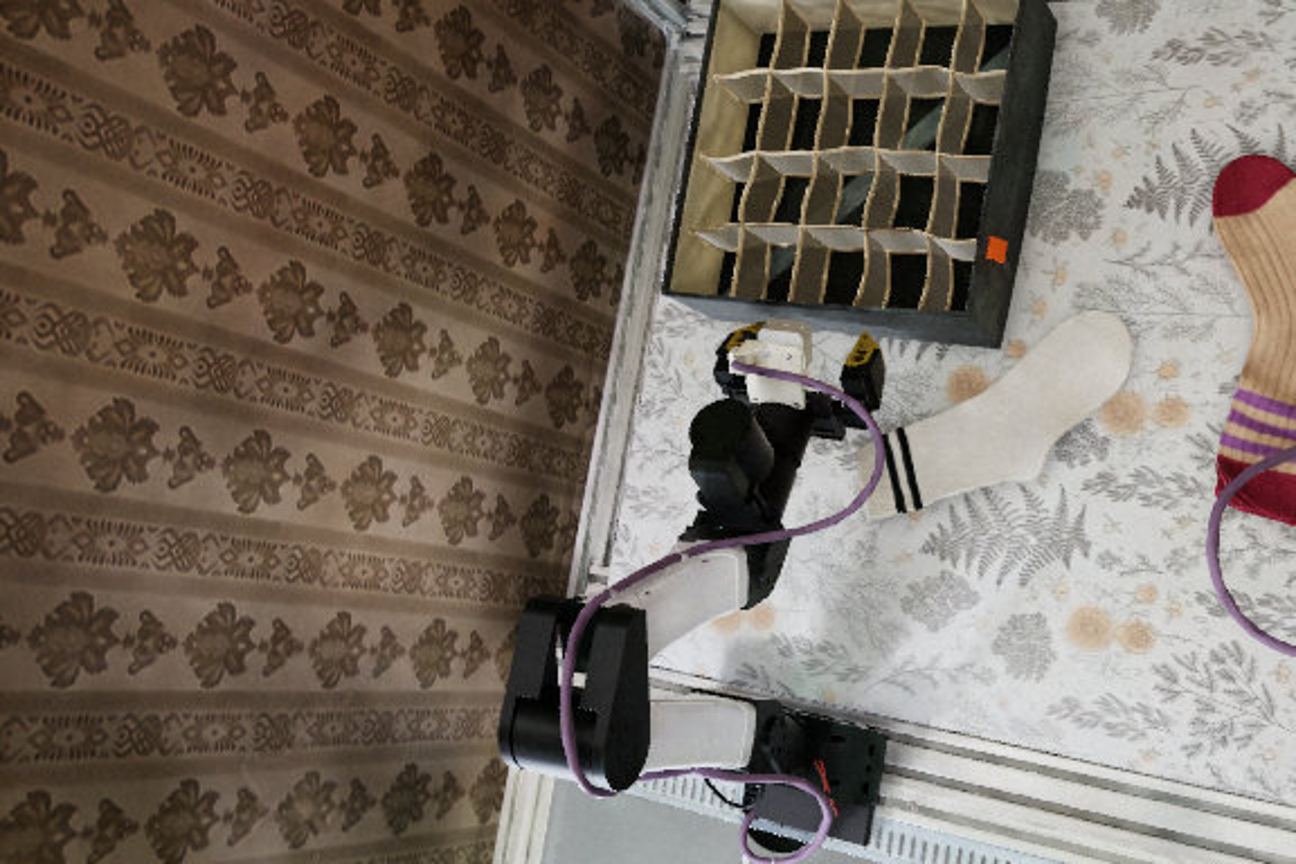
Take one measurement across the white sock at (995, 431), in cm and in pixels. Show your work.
Actual span: about 28.6 cm
Opposite edges: (866, 514), (1131, 346)
Span in pixels = sqrt((1131 - 866)^2 + (514 - 346)^2) = 314 px
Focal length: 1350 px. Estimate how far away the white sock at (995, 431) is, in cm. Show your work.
Distance from the camera = focal length * actual span / span in pixels = 1350 * 28.6 / 314 = 123.0 cm
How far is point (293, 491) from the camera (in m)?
1.137
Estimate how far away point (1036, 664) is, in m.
1.215
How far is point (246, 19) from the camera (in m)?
1.038
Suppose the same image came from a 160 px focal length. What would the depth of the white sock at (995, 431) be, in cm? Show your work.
Distance from the camera = focal length * actual span / span in pixels = 160 * 28.6 / 314 = 14.6 cm
